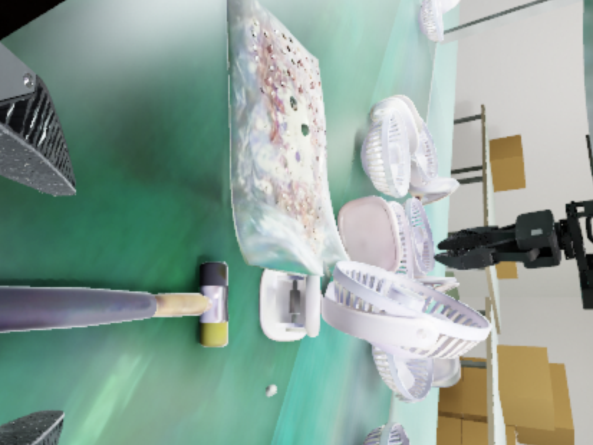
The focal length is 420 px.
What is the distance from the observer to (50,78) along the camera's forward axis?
230mm

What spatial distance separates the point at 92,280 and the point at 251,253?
0.508 feet

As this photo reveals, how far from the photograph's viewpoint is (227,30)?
1.322 ft

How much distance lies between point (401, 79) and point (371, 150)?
48.9 centimetres

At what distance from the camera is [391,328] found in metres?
0.360

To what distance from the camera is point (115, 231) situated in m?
0.260

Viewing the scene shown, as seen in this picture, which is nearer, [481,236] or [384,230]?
[384,230]

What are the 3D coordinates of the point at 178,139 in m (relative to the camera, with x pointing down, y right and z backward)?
(-0.065, -0.093, -0.327)

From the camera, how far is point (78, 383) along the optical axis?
0.223 metres

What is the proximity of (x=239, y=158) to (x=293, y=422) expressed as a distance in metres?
0.286

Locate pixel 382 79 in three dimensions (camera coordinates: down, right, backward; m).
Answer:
(-0.305, 0.178, -0.962)

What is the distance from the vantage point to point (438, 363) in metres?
0.751

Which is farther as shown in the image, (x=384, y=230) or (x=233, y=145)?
(x=384, y=230)

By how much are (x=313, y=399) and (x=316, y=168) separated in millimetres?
278

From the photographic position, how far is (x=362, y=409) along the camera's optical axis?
0.647 meters

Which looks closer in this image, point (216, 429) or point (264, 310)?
point (216, 429)

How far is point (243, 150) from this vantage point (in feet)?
1.304
